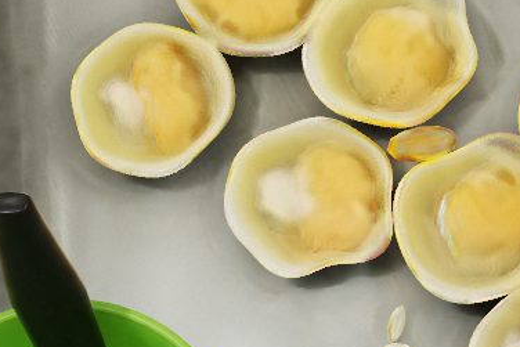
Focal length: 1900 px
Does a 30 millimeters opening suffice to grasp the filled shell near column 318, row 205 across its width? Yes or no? no
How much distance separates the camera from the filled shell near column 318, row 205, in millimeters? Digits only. 598
